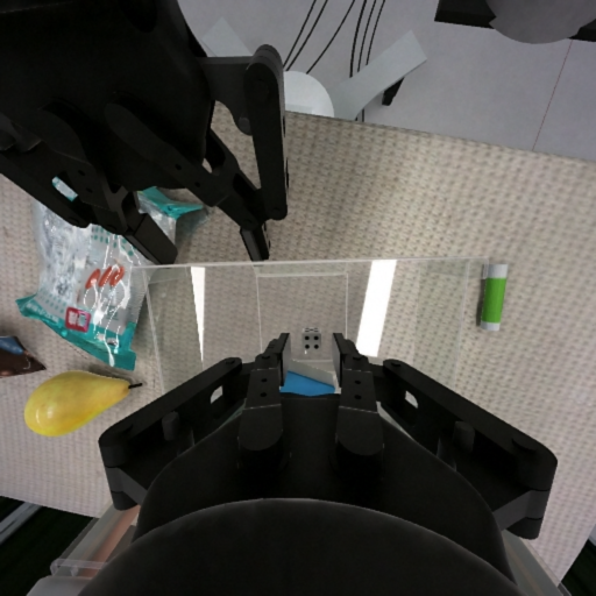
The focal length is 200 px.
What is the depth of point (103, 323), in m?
0.226
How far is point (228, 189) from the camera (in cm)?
10.0
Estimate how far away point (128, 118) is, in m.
0.069
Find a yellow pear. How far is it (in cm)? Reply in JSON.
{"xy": [55, 411], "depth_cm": 22.1}
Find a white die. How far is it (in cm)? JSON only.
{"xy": [307, 338], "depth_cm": 16.2}
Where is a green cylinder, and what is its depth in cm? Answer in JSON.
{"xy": [494, 305], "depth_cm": 21.3}
